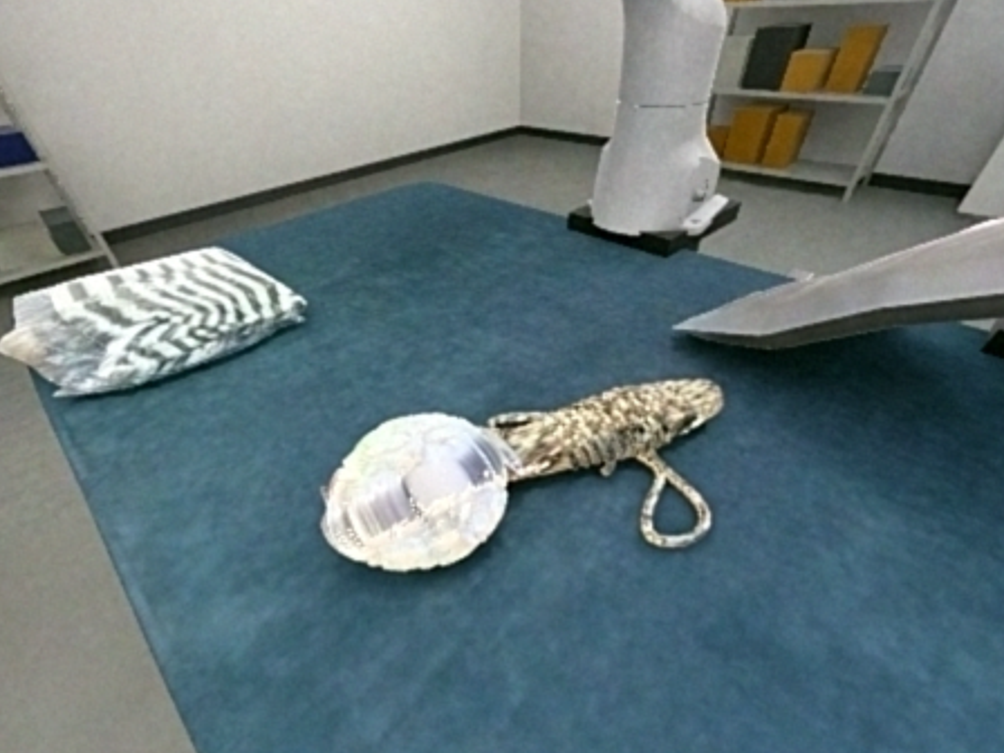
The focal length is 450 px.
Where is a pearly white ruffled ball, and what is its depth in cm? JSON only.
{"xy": [433, 494], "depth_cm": 22.4}
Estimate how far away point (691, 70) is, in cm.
50.4
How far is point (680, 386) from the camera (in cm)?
34.1
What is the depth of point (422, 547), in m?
0.238
